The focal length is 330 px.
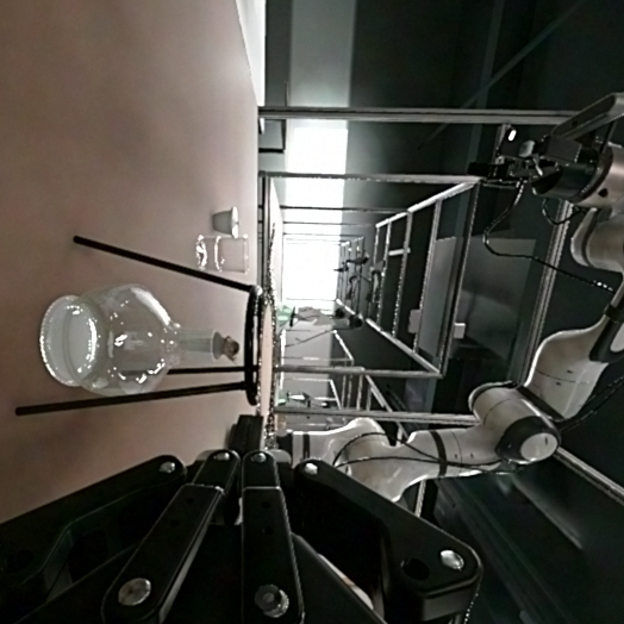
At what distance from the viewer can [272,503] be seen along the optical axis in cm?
8.1

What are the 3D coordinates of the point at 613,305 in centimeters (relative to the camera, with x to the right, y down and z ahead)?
(50.4, 0.5, 61.8)

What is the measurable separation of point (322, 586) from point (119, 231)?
299mm

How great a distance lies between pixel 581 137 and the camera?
0.674 meters

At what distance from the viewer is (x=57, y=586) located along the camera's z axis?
0.212ft

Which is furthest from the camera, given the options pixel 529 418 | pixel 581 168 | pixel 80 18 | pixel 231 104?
pixel 231 104

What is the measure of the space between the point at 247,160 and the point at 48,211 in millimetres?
945

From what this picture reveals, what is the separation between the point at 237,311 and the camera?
90.4cm

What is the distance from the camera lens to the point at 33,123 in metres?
0.192

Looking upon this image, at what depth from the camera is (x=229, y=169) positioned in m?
0.778

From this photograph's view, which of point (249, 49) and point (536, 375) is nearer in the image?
point (536, 375)

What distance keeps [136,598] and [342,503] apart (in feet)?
0.190

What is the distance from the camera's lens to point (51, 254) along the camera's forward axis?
0.196 metres

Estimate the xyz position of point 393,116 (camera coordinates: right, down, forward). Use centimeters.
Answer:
(27.4, -66.8, 137.1)

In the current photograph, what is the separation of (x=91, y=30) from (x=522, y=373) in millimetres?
1724

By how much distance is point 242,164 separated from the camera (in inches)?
38.23

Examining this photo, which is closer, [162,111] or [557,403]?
[162,111]
